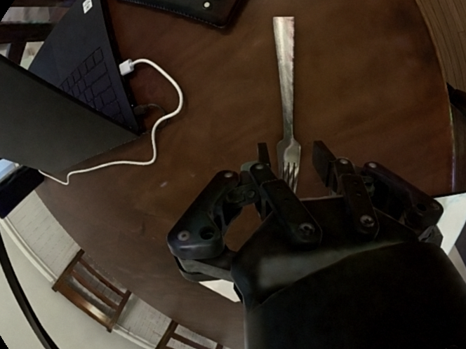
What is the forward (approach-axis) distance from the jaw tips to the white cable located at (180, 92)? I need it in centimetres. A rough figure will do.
7 cm
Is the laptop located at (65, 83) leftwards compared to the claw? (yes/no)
yes
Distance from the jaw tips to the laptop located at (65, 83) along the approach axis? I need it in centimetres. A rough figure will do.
11 cm
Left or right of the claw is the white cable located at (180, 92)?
left
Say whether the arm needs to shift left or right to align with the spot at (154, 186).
left
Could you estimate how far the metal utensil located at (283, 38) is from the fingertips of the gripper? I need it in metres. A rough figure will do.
0.11 m
